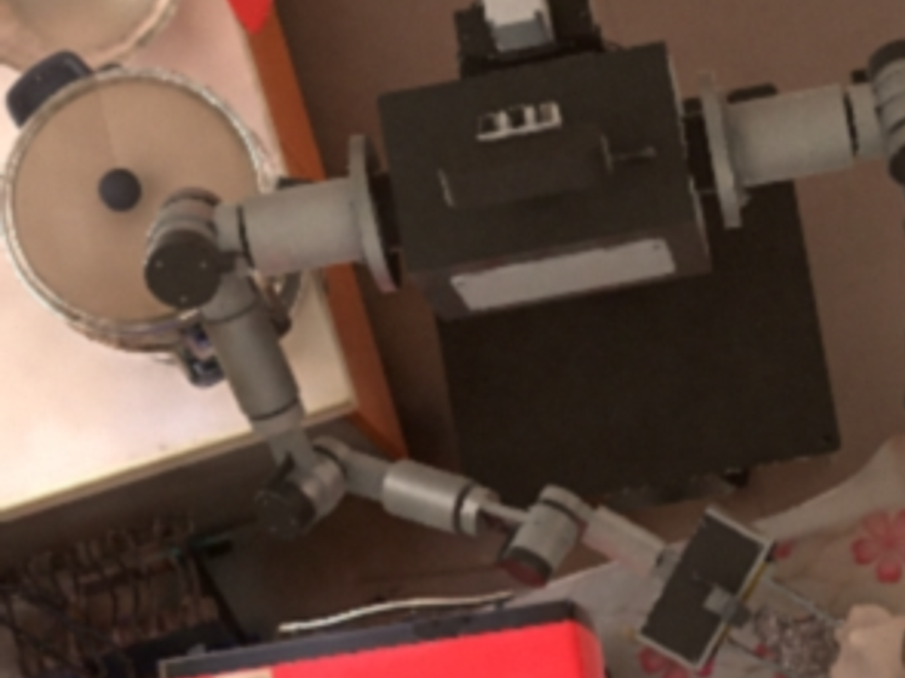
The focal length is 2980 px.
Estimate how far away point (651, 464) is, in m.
3.923
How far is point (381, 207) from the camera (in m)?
2.936
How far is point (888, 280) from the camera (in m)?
4.248
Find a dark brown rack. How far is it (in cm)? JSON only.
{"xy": [41, 566], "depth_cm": 399.1}
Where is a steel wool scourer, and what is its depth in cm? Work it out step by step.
Location: (789, 639)
Edges: (759, 610), (833, 664)
Size in pixels = √((833 - 759)² + (664 - 610)²) = 92 px
Actual size ≈ 9.9 cm
Distance from the camera = focal length × actual size / size in pixels = 2980 × 9.9 / 92 = 320.7 cm
